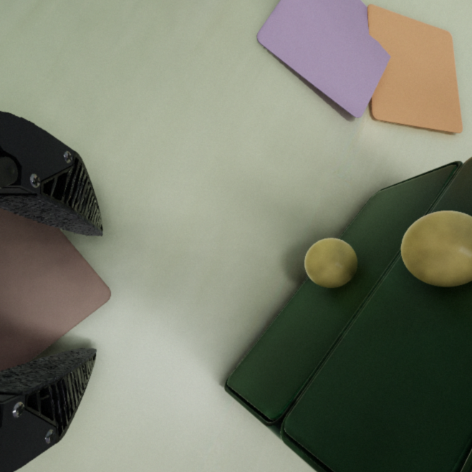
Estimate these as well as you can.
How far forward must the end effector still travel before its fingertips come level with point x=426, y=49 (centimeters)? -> 10.9 centimeters
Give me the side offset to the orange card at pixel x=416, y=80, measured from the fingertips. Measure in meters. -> 0.227 meters right
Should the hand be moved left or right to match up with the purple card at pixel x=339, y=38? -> Right
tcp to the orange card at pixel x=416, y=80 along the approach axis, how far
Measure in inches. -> 4.0 inches
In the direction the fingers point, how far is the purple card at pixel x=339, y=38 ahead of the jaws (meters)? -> 0.069 meters
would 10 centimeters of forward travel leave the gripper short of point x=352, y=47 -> No
